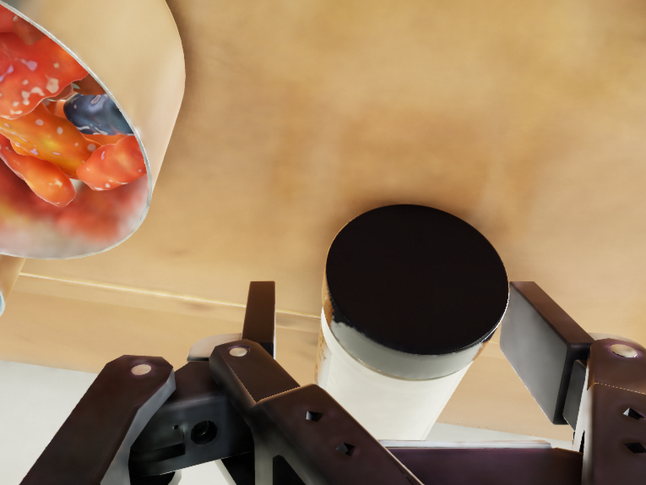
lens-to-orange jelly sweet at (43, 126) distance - 12.0 centimetres
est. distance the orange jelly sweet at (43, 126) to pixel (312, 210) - 7.2 centimetres
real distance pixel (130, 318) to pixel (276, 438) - 14.8 centimetres
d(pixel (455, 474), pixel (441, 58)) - 8.0 centimetres
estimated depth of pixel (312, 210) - 16.2 centimetres
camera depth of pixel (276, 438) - 9.1 centimetres
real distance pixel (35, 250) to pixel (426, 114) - 9.5 centimetres
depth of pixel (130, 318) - 22.2 centimetres
